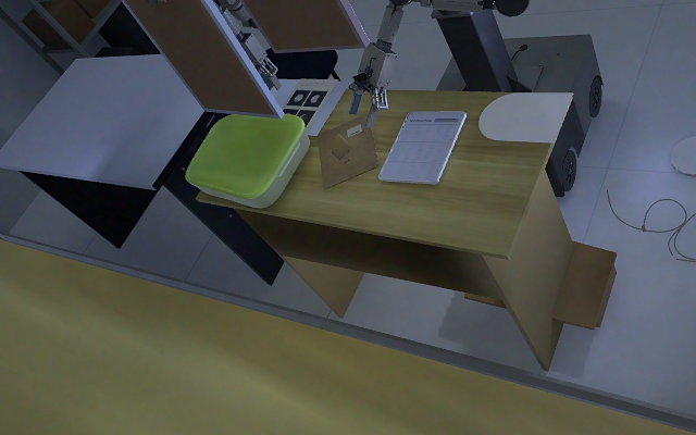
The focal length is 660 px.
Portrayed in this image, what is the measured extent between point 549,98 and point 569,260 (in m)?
0.62

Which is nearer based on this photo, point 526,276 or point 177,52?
point 177,52

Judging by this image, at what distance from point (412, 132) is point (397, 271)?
0.38 metres

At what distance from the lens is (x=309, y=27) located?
1011mm

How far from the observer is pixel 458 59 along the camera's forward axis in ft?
6.91

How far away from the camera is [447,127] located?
1.64 m

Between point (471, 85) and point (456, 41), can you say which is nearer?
point (456, 41)

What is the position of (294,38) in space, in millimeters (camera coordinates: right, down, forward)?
(-85, -283, 1050)

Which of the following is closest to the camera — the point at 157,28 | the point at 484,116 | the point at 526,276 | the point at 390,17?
the point at 157,28

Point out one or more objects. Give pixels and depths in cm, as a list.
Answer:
- brown backing board [349,145]: 177.5 cm
- rectangular sheet [429,132]: 165.9 cm
- white arched board [505,115]: 158.2 cm
- green lid [221,163]: 187.1 cm

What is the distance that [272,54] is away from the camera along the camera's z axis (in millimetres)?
2827

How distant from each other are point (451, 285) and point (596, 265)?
20.35 inches

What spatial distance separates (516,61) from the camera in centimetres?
231.1

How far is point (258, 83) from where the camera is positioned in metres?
1.22

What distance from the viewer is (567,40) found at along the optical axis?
88.80 inches

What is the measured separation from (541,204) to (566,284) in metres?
0.34

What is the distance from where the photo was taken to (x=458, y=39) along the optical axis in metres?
2.03

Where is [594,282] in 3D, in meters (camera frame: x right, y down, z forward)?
(0.711, 0.187, 1.914)
